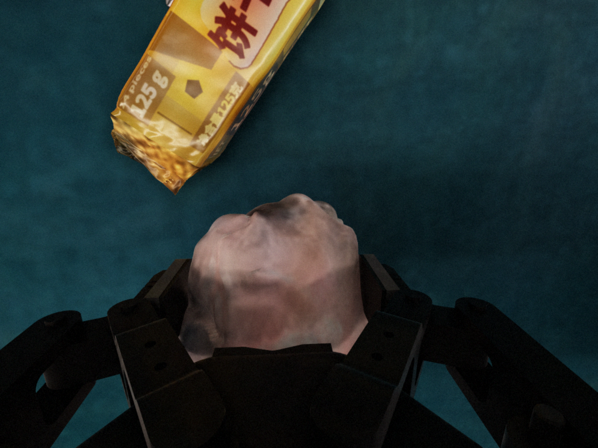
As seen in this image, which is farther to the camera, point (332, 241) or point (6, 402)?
point (332, 241)

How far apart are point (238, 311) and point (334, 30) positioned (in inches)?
7.37

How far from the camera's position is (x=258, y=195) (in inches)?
8.89

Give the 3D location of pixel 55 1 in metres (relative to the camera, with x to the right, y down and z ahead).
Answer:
(-0.147, -0.135, 0.184)

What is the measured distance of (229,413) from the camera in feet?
0.200

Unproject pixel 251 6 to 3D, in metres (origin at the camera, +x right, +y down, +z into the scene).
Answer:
(-0.024, -0.110, 0.154)

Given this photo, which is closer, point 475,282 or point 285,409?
point 285,409

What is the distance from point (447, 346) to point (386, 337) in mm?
36

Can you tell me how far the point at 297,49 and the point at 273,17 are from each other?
45 mm

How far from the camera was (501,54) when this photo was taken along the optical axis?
0.208 meters

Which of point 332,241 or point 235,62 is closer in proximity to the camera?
point 332,241

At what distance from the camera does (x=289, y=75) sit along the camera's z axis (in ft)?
0.669

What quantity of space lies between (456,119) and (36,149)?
293mm

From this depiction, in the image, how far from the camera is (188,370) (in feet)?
0.209

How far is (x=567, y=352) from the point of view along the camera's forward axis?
0.286 metres

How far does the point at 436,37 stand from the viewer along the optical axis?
7.98 inches

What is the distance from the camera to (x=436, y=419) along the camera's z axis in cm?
6.0
